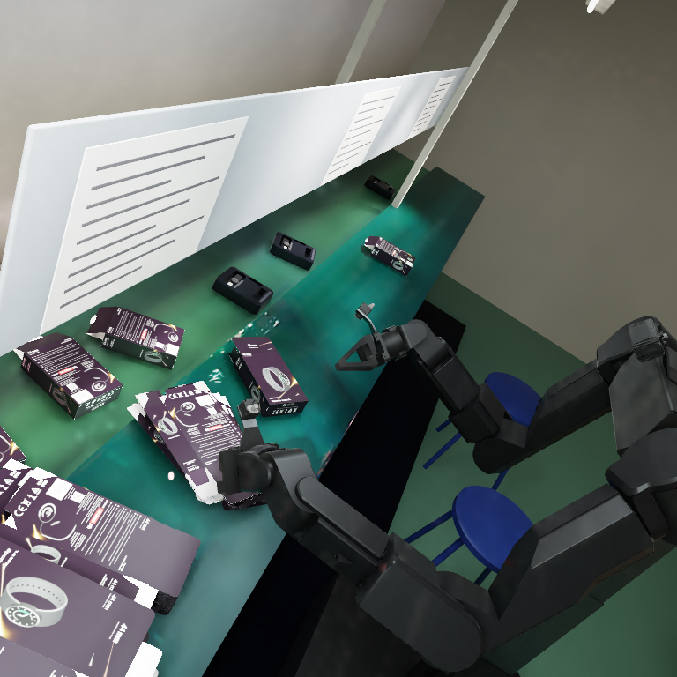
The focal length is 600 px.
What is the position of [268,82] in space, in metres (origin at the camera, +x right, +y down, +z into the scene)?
(-0.243, -0.887, 2.084)

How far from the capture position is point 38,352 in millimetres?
1112

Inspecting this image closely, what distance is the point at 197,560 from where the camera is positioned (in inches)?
36.71

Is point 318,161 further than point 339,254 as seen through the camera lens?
No

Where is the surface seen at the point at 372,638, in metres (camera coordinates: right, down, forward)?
(0.088, 0.778, 1.559)

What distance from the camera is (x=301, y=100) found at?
89.2cm

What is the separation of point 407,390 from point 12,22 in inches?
90.74

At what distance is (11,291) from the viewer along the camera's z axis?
1.725ft

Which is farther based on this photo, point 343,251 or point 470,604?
point 343,251

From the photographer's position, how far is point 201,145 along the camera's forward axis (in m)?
0.683

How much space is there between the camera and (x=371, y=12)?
231.5cm

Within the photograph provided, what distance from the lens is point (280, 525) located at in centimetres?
83.6

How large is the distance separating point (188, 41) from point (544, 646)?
159.1 centimetres

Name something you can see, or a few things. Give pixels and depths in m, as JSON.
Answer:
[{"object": "stool", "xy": [498, 531], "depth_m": 1.774}, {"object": "black rectangular block", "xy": [234, 284], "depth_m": 1.612}, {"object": "open dark purple box", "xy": [261, 383], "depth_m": 1.257}]

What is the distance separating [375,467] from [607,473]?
1.668 meters

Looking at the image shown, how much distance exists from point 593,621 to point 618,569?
6.133 feet

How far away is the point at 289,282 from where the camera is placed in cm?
181.2

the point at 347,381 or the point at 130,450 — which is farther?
the point at 347,381
